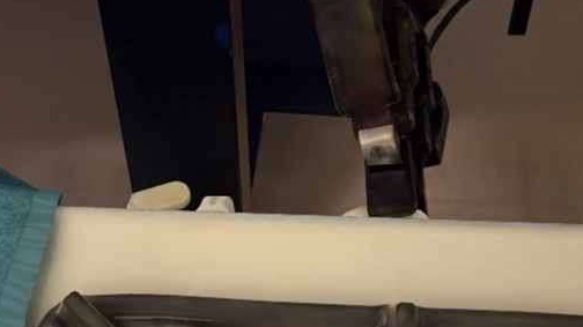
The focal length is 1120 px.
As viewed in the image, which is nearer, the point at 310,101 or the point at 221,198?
the point at 221,198

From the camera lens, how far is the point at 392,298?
0.419 metres

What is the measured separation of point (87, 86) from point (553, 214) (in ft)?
2.388

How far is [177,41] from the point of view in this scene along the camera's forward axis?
944mm

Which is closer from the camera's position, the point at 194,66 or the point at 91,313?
the point at 91,313

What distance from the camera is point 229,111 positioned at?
1006mm

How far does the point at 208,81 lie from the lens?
0.978 meters

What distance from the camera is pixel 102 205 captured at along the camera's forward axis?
62.80 inches

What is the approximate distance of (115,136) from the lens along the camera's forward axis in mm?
1679

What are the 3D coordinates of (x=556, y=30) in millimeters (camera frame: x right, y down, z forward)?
(419, -211, 1818)

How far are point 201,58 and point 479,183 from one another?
75.4 centimetres

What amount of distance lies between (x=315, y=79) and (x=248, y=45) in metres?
0.099

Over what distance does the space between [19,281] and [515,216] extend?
1.240 meters

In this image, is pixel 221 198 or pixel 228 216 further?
pixel 221 198

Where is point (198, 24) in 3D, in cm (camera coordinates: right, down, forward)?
(-7.7, -11.5, 92.7)

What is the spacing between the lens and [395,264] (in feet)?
1.402

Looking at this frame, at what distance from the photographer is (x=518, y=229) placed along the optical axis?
0.435 meters

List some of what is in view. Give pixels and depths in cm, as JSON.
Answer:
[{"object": "burner grate", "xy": [186, 324], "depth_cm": 40.1}]
